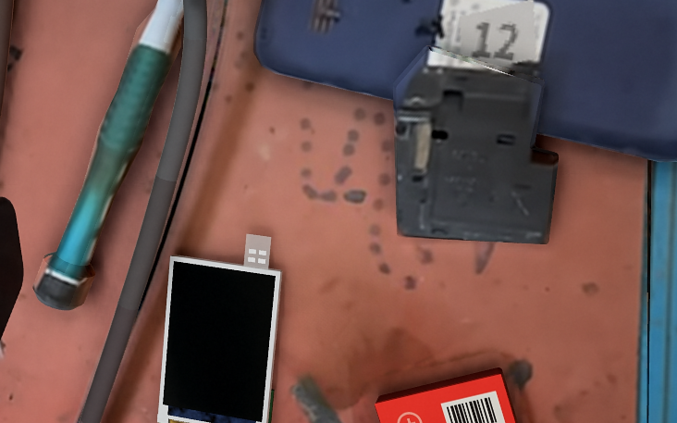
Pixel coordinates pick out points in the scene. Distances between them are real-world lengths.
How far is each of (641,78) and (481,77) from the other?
0.038m

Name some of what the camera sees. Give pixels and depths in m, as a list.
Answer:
- black screen (240,323): 0.231 m
- green screwdriver (91,210): 0.228 m

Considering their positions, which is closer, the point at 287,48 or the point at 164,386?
the point at 287,48

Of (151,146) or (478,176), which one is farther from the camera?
(151,146)

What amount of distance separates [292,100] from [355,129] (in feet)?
0.062

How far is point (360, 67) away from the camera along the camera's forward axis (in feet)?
0.700

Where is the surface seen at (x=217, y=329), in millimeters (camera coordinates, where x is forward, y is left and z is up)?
(232, 33, -33)

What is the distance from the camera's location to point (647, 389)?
0.713ft

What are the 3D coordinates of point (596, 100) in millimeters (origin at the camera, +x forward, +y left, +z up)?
(203, -62, 27)

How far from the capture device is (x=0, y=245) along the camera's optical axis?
0.089m

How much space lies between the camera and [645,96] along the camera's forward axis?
0.657 feet

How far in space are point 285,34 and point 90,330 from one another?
10.4 cm

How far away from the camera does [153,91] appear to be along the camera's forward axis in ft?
0.734

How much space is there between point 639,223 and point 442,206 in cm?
4.9

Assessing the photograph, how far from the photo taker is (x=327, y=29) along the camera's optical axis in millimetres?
214

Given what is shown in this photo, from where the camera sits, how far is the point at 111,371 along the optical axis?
0.759ft

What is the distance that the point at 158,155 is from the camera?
235mm

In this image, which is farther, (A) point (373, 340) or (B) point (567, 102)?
(A) point (373, 340)
